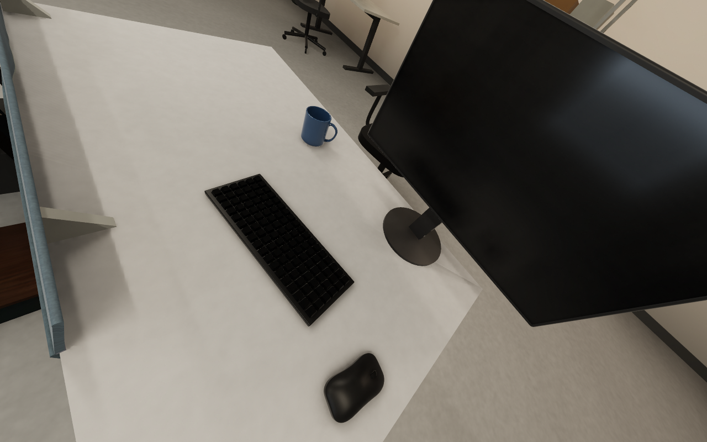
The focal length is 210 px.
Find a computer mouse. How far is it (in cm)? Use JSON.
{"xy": [348, 383], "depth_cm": 32.9}
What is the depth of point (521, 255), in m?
0.391
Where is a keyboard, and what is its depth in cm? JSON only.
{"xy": [316, 268], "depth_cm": 43.2}
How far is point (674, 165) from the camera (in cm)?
24.5
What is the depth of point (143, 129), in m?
0.483
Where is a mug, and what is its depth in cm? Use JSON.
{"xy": [312, 133], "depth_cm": 64.4}
